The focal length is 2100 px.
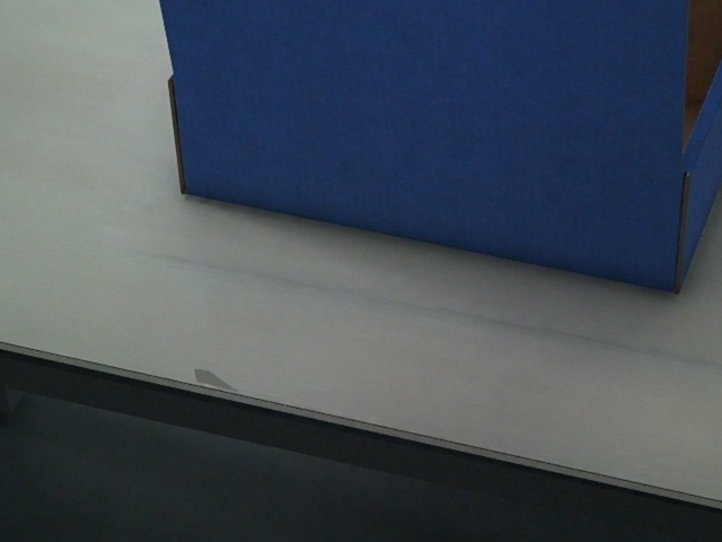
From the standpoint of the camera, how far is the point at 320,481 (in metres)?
2.115

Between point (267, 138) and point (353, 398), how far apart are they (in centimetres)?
17.6

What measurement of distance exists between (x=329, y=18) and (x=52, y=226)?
8.99 inches

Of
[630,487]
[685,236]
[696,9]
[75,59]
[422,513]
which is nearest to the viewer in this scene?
[630,487]

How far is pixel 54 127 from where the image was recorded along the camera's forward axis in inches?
51.64

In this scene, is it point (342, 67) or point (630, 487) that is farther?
point (342, 67)

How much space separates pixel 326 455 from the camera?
111.2cm

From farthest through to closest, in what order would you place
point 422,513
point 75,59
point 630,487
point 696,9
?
point 422,513, point 75,59, point 696,9, point 630,487

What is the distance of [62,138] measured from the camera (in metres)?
1.302

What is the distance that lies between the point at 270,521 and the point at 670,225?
3.309 feet

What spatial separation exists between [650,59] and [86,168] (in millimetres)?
383

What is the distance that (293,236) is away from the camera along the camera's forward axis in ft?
4.001

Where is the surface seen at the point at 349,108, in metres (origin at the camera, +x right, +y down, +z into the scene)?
(-0.007, -0.090, 1.166)

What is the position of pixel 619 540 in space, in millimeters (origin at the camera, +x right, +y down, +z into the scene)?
(252, 262, 2040)

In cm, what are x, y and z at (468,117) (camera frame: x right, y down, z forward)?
(5.9, -8.3, 113.9)

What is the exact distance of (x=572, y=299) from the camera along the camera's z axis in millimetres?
1168

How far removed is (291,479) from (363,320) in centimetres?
97.8

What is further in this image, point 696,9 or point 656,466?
point 696,9

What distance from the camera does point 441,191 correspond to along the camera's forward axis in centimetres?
118.0

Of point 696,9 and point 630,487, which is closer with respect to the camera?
point 630,487

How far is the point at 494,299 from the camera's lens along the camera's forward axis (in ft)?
3.840

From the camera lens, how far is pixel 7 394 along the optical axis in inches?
86.10

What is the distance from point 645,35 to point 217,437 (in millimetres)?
1190
